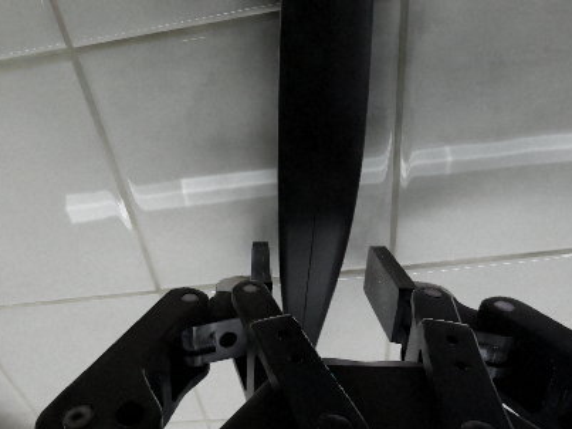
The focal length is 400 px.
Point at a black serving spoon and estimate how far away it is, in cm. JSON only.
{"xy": [331, 37], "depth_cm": 11.1}
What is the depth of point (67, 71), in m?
0.141
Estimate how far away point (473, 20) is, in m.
0.127
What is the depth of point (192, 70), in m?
0.139
